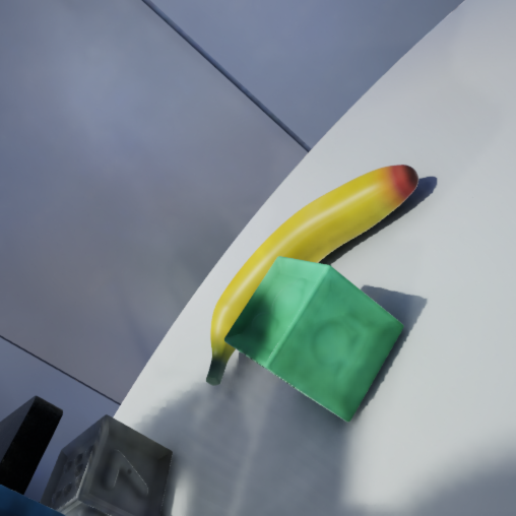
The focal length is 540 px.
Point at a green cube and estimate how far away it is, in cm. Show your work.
Location: (327, 339)
Edge pixels: (256, 290), (379, 370)
Size in the image = √((379 − 256)² + (370 − 290)²) = 147 px
Physical size ≈ 7.4 cm
Distance = focal length × physical size ÷ size in the image = 540 × 7.4 ÷ 147 = 27.2 cm
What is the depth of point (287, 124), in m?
1.117
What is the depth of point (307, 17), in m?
0.975
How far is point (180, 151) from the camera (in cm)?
119.5
